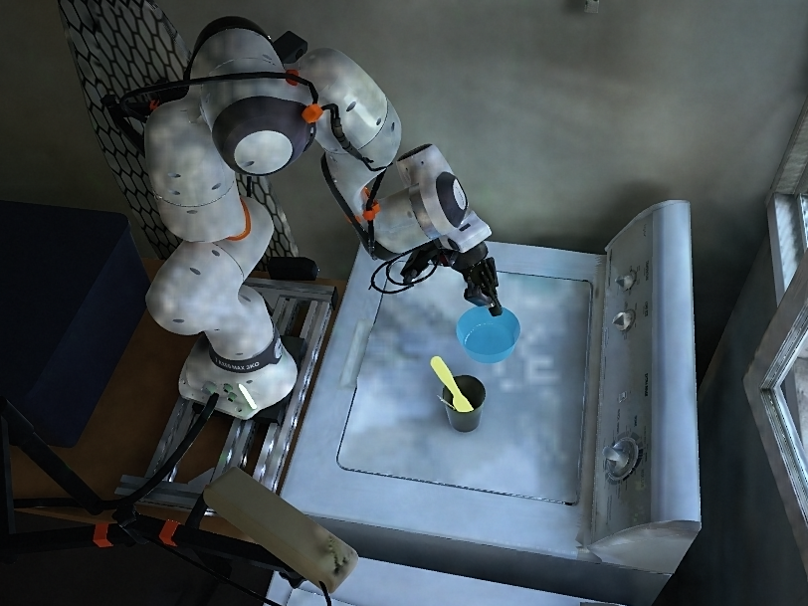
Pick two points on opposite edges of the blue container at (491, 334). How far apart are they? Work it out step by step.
Real span ≈ 11.7 cm
Edges: (456, 334), (519, 334)
Span in the image = 519 − 456 = 63 px
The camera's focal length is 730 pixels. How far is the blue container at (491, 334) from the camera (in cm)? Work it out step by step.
Distance = focal length × real span ÷ span in the image = 730 × 11.7 ÷ 63 = 135.6 cm
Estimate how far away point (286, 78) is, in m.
0.855
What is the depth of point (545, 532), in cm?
124.4
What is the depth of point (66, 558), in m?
2.202
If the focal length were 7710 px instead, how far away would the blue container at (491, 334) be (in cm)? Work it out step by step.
Distance = focal length × real span ÷ span in the image = 7710 × 11.7 ÷ 63 = 1431.9 cm
